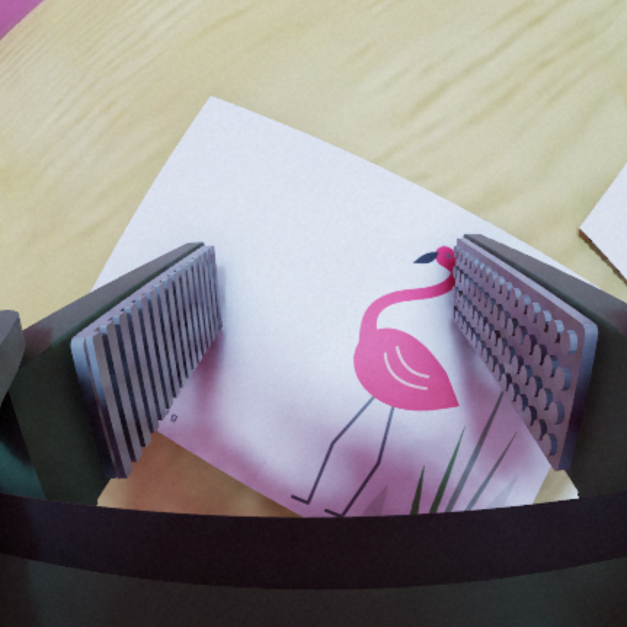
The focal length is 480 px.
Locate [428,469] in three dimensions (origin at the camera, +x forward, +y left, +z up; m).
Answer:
(0.117, -0.030, -0.040)

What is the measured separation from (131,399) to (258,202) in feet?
0.261

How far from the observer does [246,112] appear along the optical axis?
137mm

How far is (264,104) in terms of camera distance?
0.458 feet

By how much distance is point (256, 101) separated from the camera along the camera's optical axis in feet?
0.459

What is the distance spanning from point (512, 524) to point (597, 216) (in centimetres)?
13.3

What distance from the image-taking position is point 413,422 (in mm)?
119

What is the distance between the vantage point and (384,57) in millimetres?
140

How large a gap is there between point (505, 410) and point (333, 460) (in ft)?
0.156

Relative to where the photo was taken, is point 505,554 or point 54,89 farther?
point 54,89

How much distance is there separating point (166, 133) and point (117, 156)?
1.8 cm

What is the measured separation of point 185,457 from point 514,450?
0.291 feet

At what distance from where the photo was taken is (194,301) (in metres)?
0.100

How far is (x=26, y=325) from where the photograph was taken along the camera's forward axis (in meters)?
0.132

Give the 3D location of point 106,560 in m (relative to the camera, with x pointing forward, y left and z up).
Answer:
(0.021, 0.011, -0.013)

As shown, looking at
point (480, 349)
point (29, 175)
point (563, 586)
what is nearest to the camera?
point (563, 586)

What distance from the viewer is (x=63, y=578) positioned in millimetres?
19

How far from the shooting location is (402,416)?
120 millimetres

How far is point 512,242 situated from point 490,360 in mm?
54

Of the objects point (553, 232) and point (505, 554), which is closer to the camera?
point (505, 554)

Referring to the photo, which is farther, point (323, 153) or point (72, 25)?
point (72, 25)

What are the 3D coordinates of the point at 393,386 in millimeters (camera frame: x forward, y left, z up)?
(122, -21, -19)

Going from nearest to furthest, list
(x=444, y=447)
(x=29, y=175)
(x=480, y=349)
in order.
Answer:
(x=480, y=349) → (x=444, y=447) → (x=29, y=175)
